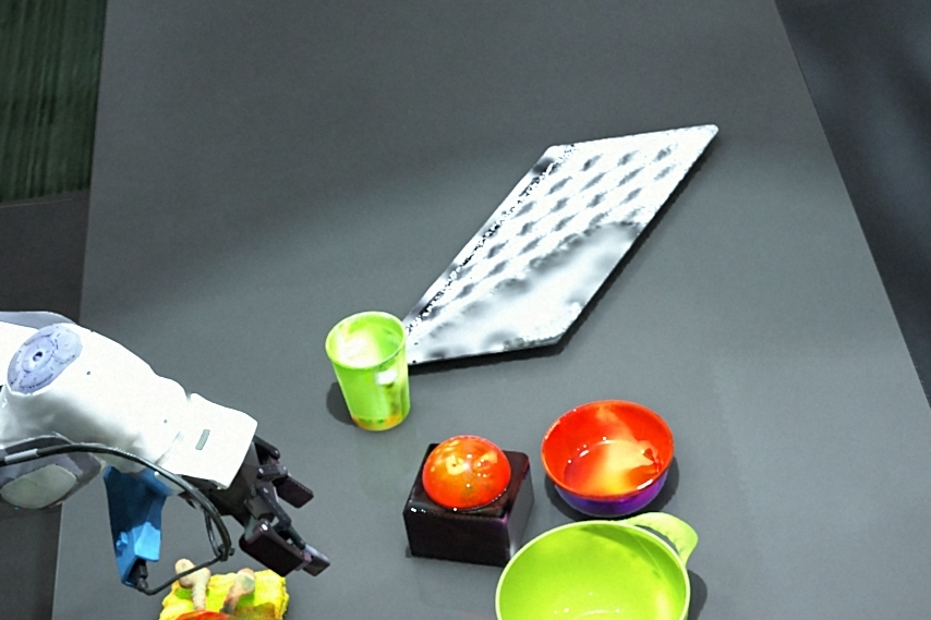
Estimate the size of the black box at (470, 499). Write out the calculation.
Physical size ≈ 13.6 cm
Opposite edges: (451, 562), (489, 441)
Size in the image = sqrt((489 - 451)^2 + (562 - 441)^2) = 127 px
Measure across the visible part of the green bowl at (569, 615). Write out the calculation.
Physical size ≈ 18.8 cm
Opposite edges: (496, 607), (688, 607)
Size in the image = 688 - 496 = 192 px
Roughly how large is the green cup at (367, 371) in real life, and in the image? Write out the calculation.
Physical size ≈ 13.2 cm
Opposite edges: (364, 312), (370, 430)
Size in the image = sqrt((370 - 364)^2 + (430 - 312)^2) = 118 px
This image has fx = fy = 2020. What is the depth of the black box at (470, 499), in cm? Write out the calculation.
Distance = focal length * physical size / size in the image = 2020 * 13.6 / 127 = 216.3 cm
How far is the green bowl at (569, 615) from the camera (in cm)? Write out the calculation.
Distance = focal length * physical size / size in the image = 2020 * 18.8 / 192 = 197.8 cm
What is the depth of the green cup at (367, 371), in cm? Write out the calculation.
Distance = focal length * physical size / size in the image = 2020 * 13.2 / 118 = 226.0 cm
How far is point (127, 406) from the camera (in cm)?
167.0
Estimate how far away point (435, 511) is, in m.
2.063
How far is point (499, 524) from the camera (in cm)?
205.2
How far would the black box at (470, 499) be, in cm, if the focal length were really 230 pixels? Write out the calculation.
Distance = focal length * physical size / size in the image = 230 * 13.6 / 127 = 24.6 cm
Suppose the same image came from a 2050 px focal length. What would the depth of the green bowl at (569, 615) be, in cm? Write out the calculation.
Distance = focal length * physical size / size in the image = 2050 * 18.8 / 192 = 200.7 cm
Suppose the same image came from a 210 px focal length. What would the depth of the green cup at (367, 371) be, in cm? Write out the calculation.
Distance = focal length * physical size / size in the image = 210 * 13.2 / 118 = 23.5 cm
